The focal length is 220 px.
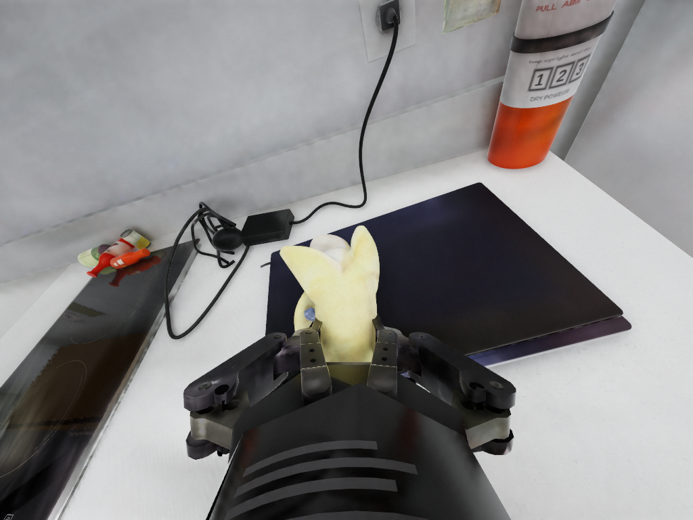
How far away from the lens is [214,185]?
0.444 meters

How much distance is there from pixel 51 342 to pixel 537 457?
749 millimetres

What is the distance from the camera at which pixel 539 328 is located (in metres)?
0.196

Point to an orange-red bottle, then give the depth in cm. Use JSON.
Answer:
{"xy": [145, 252], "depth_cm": 48.8}

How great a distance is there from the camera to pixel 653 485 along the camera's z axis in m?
0.145

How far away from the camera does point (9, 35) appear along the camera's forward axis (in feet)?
0.929

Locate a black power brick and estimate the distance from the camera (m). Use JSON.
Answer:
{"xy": [265, 227], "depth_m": 0.407}

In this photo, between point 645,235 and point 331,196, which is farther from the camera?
point 331,196

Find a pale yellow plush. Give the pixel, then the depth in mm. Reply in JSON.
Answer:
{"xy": [347, 296], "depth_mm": 159}

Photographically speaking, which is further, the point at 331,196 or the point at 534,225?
the point at 331,196

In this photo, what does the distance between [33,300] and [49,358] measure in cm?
30.8

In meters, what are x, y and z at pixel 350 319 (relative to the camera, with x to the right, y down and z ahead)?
(0.003, 0.043, 0.155)

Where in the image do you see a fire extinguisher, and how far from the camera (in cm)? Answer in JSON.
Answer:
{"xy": [571, 36], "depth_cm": 22.7}

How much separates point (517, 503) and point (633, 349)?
16.2 cm

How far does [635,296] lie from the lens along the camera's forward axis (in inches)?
8.21

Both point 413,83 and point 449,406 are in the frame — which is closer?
point 449,406

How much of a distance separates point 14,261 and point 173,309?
2.152 feet

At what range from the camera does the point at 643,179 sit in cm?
29.7

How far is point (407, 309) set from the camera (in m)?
0.240

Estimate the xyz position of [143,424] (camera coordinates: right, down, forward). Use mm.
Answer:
(-254, 205, 270)

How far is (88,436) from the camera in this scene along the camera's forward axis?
27.6 centimetres
